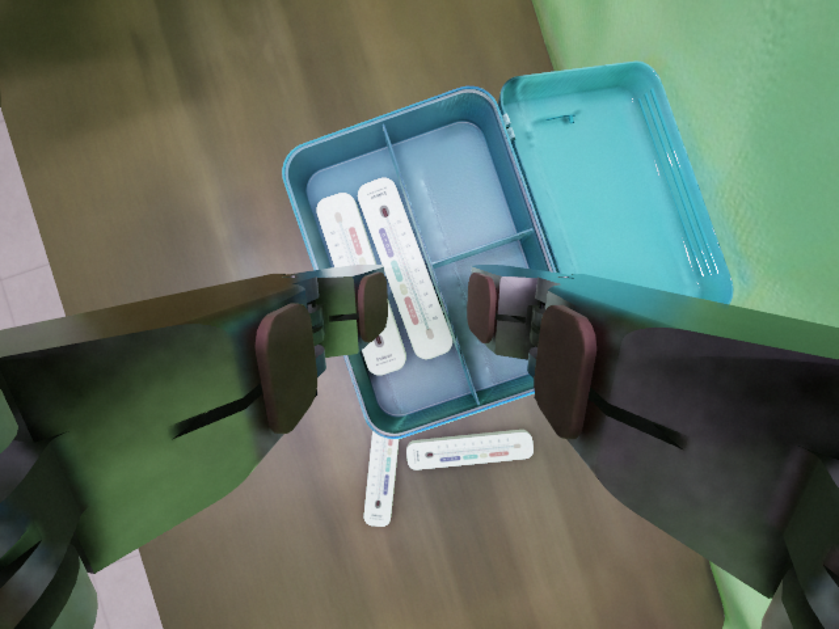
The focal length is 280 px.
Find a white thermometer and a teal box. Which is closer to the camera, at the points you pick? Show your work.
White thermometer: pixel (481, 450), depth: about 31.2 cm
Teal box: pixel (628, 159), depth: about 24.4 cm
Comparison: 24.4 < 31.2
Answer: teal box
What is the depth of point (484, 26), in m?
0.322
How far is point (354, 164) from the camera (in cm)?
22.0
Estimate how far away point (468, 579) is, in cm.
32.1
